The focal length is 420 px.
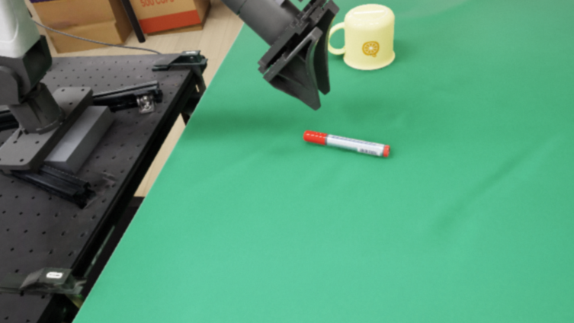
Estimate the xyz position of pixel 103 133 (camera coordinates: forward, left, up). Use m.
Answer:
(0.719, 0.318, 0.048)

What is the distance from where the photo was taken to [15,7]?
53.6cm

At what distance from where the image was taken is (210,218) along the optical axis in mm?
549

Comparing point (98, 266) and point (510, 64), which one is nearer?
point (510, 64)

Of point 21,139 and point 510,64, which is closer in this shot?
point 21,139

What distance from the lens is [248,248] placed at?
1.661ft

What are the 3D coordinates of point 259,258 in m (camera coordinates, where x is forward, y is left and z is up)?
(0.494, 0.033, -0.115)

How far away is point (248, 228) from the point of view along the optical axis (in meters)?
0.529

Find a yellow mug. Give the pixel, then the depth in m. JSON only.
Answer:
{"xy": [366, 23], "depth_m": 0.703}

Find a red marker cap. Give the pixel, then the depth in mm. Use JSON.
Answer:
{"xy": [307, 137], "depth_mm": 622}

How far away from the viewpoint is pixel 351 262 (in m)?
0.475

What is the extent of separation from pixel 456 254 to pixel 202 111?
0.469m

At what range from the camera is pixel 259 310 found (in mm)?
447

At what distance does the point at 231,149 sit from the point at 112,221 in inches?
7.97

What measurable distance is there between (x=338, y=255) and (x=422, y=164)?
0.611ft

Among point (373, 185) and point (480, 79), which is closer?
point (373, 185)

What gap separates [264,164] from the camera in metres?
0.611

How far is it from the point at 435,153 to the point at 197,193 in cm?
34.0

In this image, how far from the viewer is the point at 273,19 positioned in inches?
19.32
